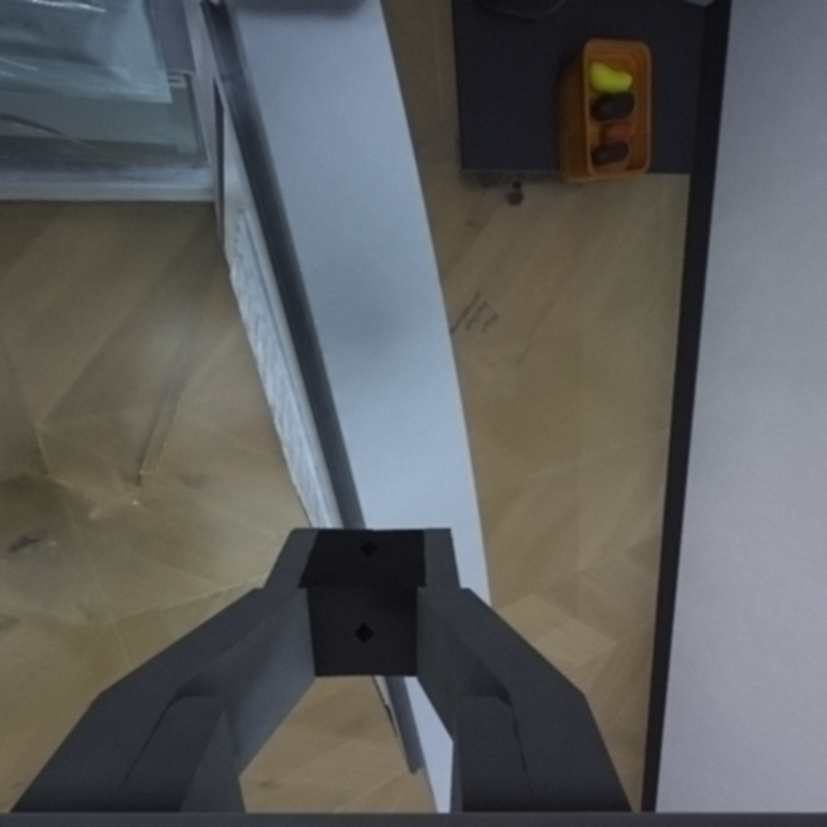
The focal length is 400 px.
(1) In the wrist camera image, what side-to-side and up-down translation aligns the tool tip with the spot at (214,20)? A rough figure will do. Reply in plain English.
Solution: Move 3 in left and 6 in up.
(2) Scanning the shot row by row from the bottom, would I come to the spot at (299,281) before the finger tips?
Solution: No.
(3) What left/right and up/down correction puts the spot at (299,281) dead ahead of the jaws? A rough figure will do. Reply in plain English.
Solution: Correction is 2 in left and 2 in up.
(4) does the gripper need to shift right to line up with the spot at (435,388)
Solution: Yes
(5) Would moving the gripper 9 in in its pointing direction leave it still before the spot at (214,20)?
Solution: No
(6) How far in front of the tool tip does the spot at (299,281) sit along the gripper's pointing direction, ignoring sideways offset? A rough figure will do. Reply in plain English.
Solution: 6 in in the pointing direction.
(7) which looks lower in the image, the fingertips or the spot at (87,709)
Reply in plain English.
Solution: In the image, the spot at (87,709) appears lower than the fingertips.
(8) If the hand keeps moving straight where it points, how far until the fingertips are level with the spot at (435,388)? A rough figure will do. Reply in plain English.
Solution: 6 in from the fingertips.
